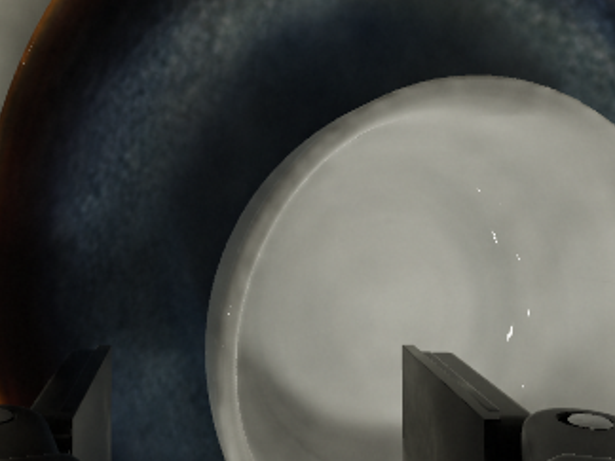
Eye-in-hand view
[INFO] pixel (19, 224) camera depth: 6.6 inches
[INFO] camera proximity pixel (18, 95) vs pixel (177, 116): pixel (18, 95)
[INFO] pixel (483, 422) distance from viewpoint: 3.7 inches
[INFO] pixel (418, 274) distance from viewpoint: 8.6 inches
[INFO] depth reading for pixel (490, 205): 8.7 inches
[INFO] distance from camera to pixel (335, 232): 8.2 inches
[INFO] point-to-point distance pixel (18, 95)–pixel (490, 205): 5.1 inches
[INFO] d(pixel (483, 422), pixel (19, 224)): 4.4 inches
